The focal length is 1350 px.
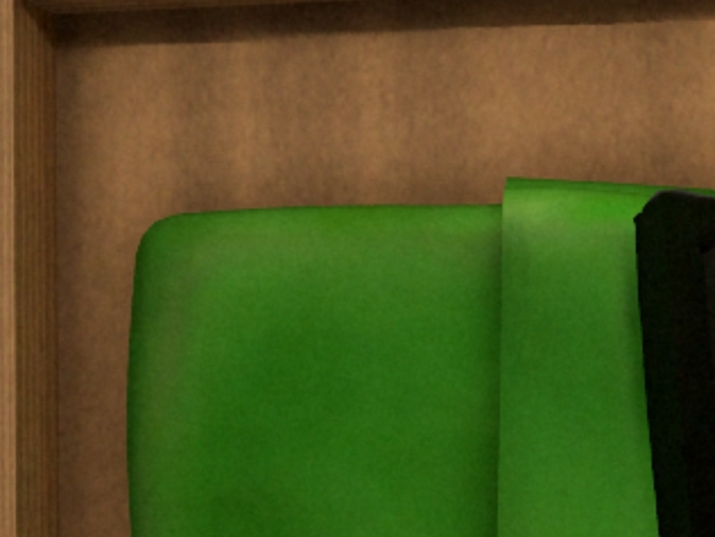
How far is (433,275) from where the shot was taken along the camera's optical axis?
0.20 metres

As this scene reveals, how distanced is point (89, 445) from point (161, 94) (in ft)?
0.18

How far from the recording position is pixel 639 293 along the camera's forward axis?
0.18 metres

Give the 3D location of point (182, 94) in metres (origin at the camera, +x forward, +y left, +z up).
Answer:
(0.210, 0.027, 0.027)

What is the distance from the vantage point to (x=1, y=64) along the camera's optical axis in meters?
0.20

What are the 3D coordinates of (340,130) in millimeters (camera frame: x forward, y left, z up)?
(207, 3, 21)

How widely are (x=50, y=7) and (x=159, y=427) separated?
0.216 feet

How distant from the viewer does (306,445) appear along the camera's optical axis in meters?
0.20

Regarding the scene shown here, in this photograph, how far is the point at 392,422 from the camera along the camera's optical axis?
19.6 centimetres

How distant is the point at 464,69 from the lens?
0.20 m

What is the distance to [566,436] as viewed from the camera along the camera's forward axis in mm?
185

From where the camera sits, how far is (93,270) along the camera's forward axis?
0.21 metres
